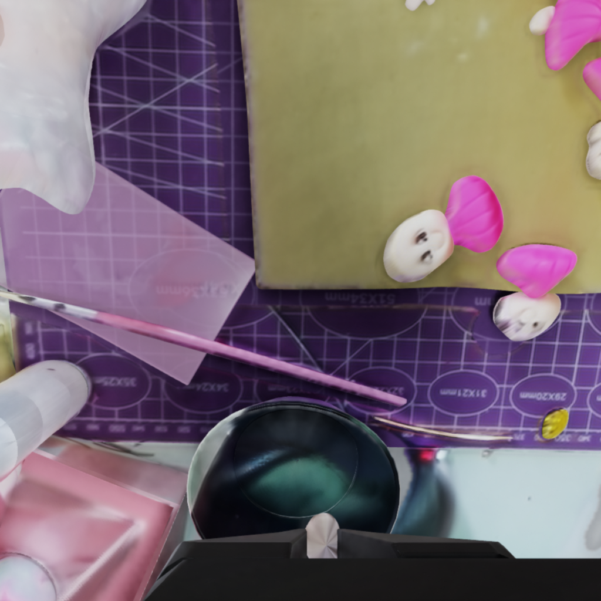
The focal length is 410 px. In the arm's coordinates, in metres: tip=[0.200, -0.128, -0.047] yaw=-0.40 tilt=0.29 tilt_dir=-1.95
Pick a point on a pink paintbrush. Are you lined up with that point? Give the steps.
Pink paintbrush: pixel (149, 331)
Spot straight below the gripper: (314, 461)
Offset right in the image ≈ -0.068 m
Offset up in the image ≈ 0.059 m
Image right, in the arm's axes = (cos(yaw), sin(yaw)) = (cos(-0.40), sin(-0.40)) = (0.921, -0.389)
Image up, in the arm's axes = (-sin(yaw), cos(yaw)) = (0.389, 0.921)
Move = offset right · image right + offset up · image up = -0.068 · (0.921, -0.389) + 0.059 · (0.389, 0.921) = (-0.040, 0.081) m
New position = tip + move = (0.200, -0.128) + (-0.040, 0.081) = (0.160, -0.047) m
Distance to move = √((-0.040)² + 0.081²) = 0.090 m
Lined up (within 0.02 m)? 0.090 ≥ 0.02, so no
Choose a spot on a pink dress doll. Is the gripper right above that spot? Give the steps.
Pink dress doll: pixel (407, 262)
Spot straight below the gripper: (314, 461)
Offset right in the image ≈ 0.034 m
Offset up in the image ≈ 0.088 m
Image right, in the arm's axes = (cos(yaw), sin(yaw)) = (cos(-0.40), sin(-0.40)) = (0.921, -0.389)
Image up, in the arm's axes = (-sin(yaw), cos(yaw)) = (0.389, 0.921)
Move = offset right · image right + offset up · image up = 0.034 · (0.921, -0.389) + 0.088 · (0.389, 0.921) = (0.066, 0.068) m
New position = tip + move = (0.200, -0.128) + (0.066, 0.068) = (0.266, -0.060) m
Distance to move = √(0.066² + 0.068²) = 0.095 m
Lined up (within 0.02 m)? 0.095 ≥ 0.02, so no
